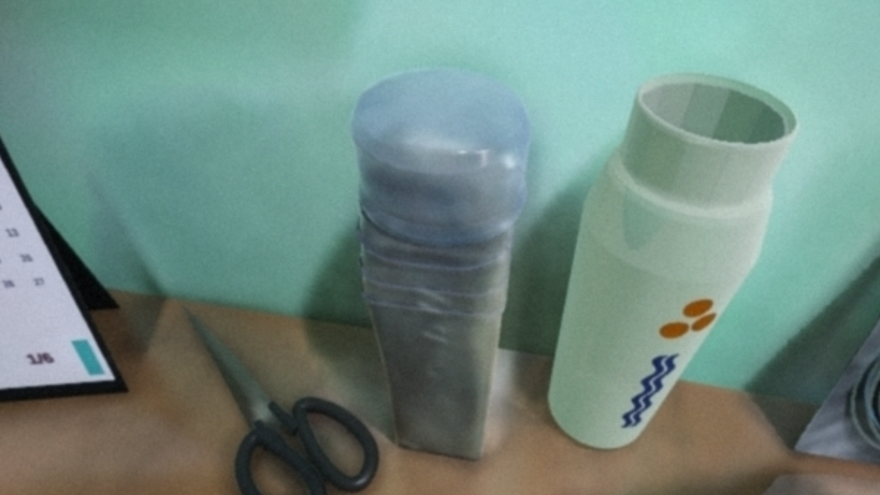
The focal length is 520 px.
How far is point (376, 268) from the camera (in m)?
0.207
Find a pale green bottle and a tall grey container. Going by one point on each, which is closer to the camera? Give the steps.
Pale green bottle: pixel (607, 332), depth ≈ 24.3 cm
Tall grey container: pixel (425, 304), depth ≈ 21.7 cm
Compare the depths: 21.7 < 24.3
Closer: tall grey container
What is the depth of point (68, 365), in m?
0.320
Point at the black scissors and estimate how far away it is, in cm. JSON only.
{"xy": [256, 413], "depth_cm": 32.3}
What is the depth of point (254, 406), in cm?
32.6
